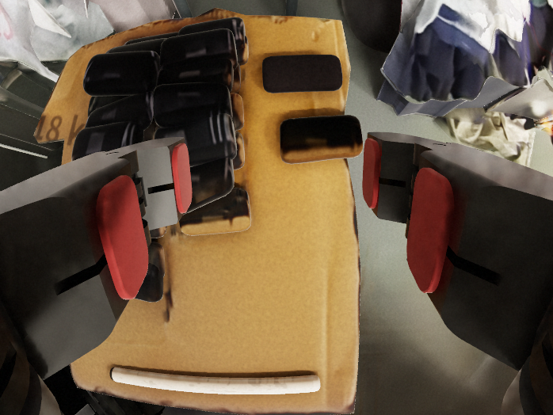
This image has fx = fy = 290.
Between the black rounded block near column 141, row 63 and pixel column 17, row 348, the one that lies farther from the camera is the black rounded block near column 141, row 63.
From where the picture was taken, pixel column 467, row 176 is about 5.9 cm away.
From the lens, pixel column 291, row 135 is about 25.5 cm away.
Pixel column 320, row 355 sits 25.9 cm from the camera.
